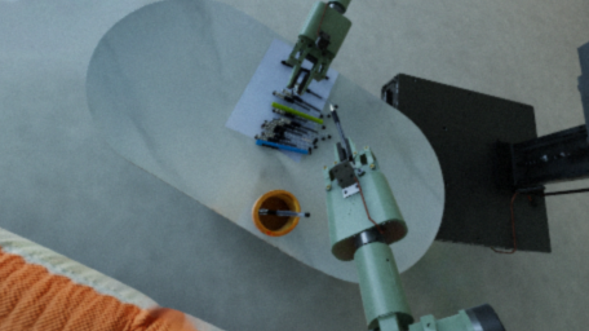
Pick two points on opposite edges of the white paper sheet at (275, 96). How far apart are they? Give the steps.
Actual span ≈ 18.6 cm
Edges: (249, 81), (310, 116)
Span in pixels = √((310 − 249)² + (116 − 81)²) = 70 px
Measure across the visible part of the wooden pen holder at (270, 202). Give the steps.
Actual span ≈ 9.3 cm
Edges: (276, 190), (276, 236)
Span in pixels = 236 − 190 = 46 px
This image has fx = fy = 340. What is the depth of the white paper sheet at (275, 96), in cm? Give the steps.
Distance = focal length × actual span / span in pixels = 340 × 18.6 / 70 = 90.3 cm
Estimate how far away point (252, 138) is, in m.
0.848
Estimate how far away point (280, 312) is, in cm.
116.8
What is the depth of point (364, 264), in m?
0.374
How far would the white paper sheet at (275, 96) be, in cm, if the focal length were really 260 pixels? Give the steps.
Distance = focal length × actual span / span in pixels = 260 × 18.6 / 70 = 69.1 cm
